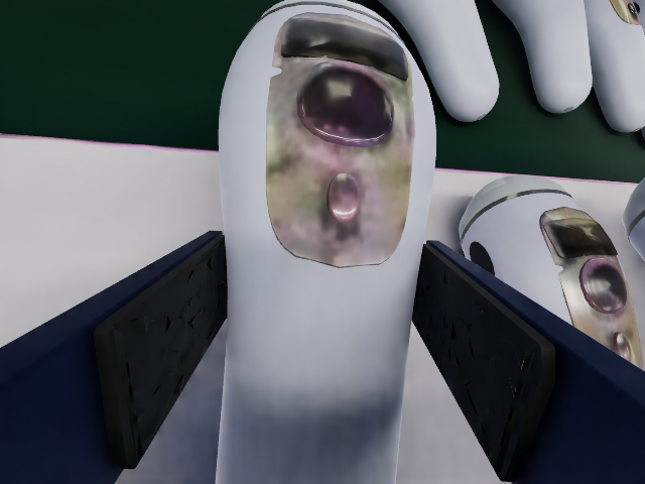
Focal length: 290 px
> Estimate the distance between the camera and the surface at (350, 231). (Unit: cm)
6.5cm
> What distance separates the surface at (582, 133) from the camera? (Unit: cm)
27.6cm
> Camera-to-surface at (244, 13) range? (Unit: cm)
20.1cm
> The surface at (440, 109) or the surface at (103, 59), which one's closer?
The surface at (103, 59)
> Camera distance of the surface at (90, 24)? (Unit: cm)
16.5cm
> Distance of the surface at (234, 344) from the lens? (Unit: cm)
6.6cm
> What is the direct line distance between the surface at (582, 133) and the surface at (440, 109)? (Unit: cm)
16.1cm
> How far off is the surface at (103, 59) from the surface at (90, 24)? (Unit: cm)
2.6cm
